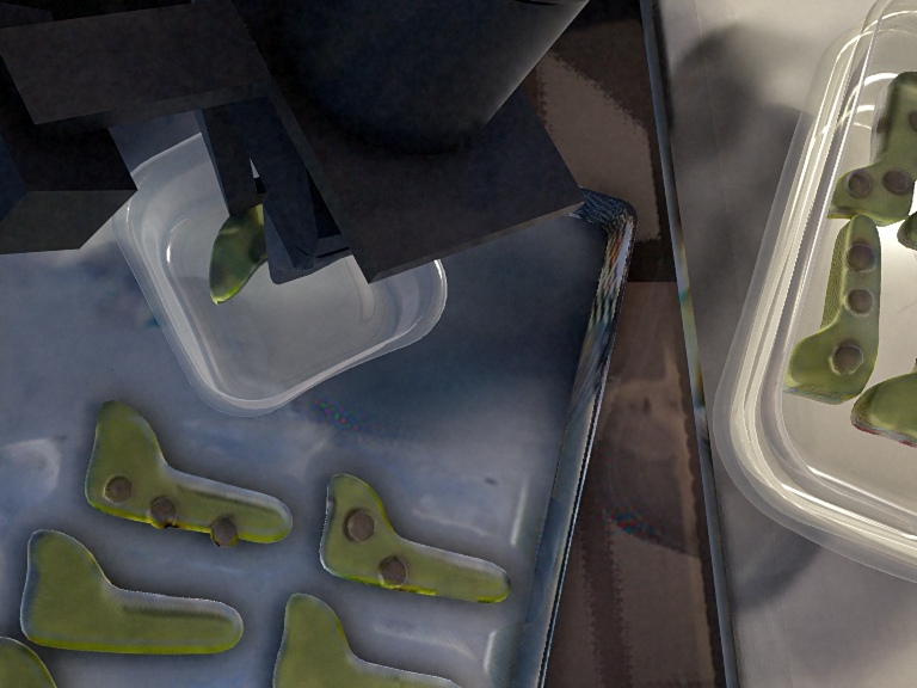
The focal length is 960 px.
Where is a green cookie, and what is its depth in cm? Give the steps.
Position in the image: (55, 604)
Opposite edges: (26, 578), (197, 653)
Size in pixels = √((197 − 26)² + (653 − 578)²) = 187 px
True size ≈ 5.9 cm
Depth = focal length × true size / size in pixels = 960 × 5.9 / 187 = 30.3 cm
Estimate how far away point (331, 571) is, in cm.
32.2
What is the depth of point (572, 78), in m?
0.390
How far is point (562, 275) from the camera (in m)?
0.367
